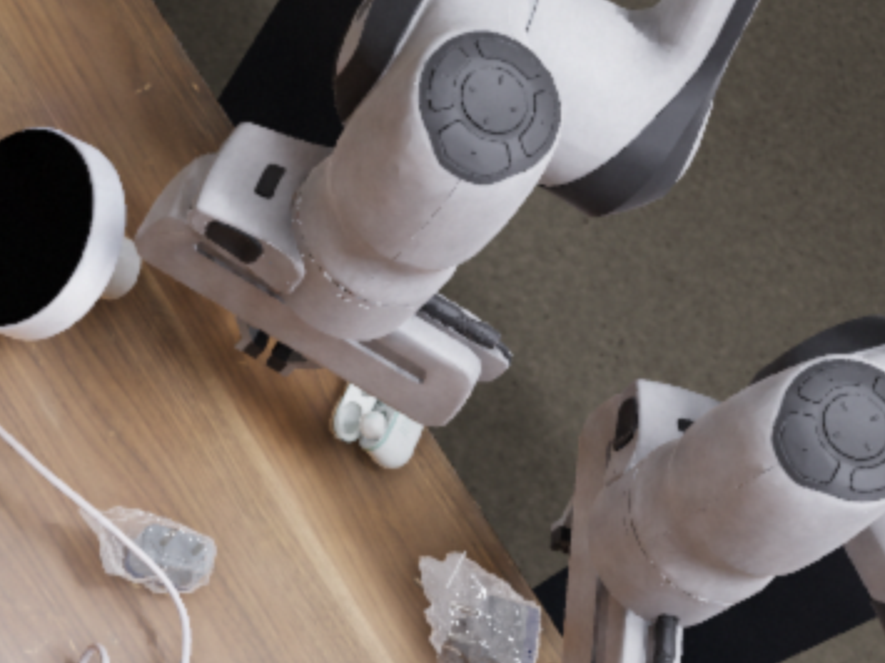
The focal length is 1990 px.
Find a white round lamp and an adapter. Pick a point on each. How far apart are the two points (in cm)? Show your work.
White round lamp: pixel (41, 195), depth ~ 112.6 cm
Adapter: pixel (183, 557), depth ~ 110.5 cm
Offset across the image ~ 21.8 cm
Depth offset = 112.6 - 110.5 = 2.1 cm
Distance = sqrt(offset across the image**2 + depth offset**2) = sqrt(21.8**2 + 2.1**2) = 21.9 cm
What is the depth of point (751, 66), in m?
2.642
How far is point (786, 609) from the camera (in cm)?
140.8
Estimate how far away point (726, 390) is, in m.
2.424
